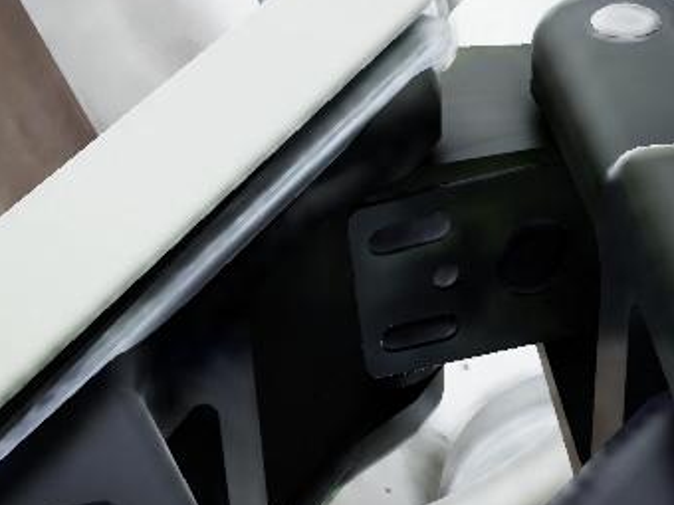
How far is the spot at pixel 244,96 located from the spot at pixel 228,420 in cm? No need to be exact. Leave out the unit. -> 2
From where this photo was taken, how far away is the spot at pixel 413,159 in cm? No need to be exact. Leave out the unit. -> 12
Say how far the spot at pixel 276,309 is from the spot at pixel 403,452. (Unit: cm) No need to be exact. Leave out the unit. -> 35
Now find how far the spot at pixel 413,159 is from the spot at pixel 292,210. (Unit: cm) No need to be exact. Leave out the unit. -> 1
